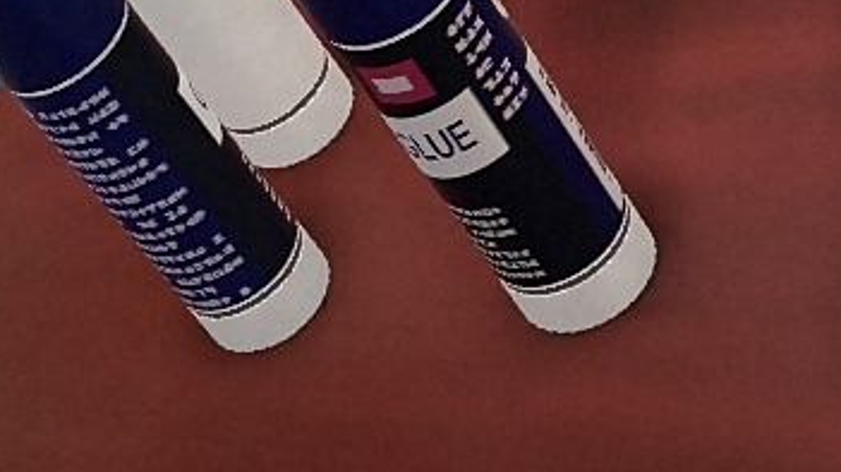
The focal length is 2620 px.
Operator: What width must the gripper clear to close on the capped dark blue glue stick near <132, 85> (mm)?
Robot: 24 millimetres
Operator: How far does the capped dark blue glue stick near <132, 85> lie from the point of view of this shot (mm)?
Robot: 429 millimetres
